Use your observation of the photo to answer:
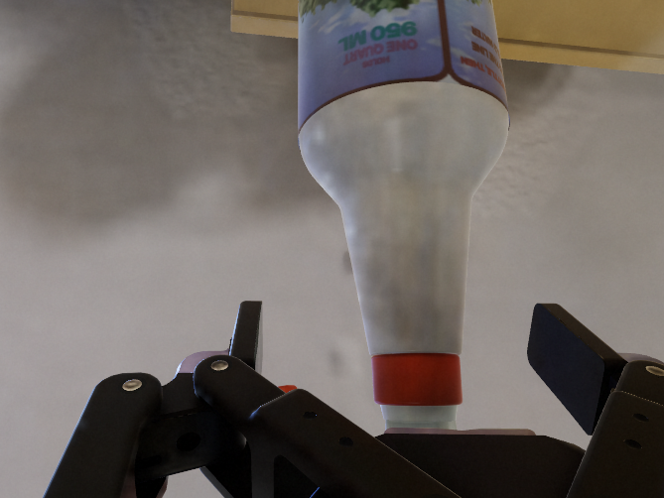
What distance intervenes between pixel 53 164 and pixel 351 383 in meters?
0.290

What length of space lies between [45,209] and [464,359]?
0.352 metres

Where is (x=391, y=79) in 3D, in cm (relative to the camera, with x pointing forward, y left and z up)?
(16.6, -2.0, 5.8)

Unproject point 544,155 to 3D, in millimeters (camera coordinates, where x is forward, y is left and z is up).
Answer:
(480, -204, 91)

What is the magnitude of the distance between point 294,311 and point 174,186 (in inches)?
5.54

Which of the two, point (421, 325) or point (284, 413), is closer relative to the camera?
point (284, 413)

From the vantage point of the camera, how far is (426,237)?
0.172 metres

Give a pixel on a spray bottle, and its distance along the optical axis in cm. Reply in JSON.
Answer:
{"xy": [408, 181], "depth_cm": 17.4}

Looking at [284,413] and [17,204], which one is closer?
[284,413]

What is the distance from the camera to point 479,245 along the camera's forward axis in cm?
43.8

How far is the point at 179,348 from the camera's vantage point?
0.357 metres

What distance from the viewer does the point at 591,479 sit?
79 mm

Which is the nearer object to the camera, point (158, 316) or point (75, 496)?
point (75, 496)

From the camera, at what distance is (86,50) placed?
39.6cm

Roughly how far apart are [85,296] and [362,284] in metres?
0.257

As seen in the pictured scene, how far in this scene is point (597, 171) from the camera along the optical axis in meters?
0.489

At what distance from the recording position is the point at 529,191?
465 mm

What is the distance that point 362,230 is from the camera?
180mm
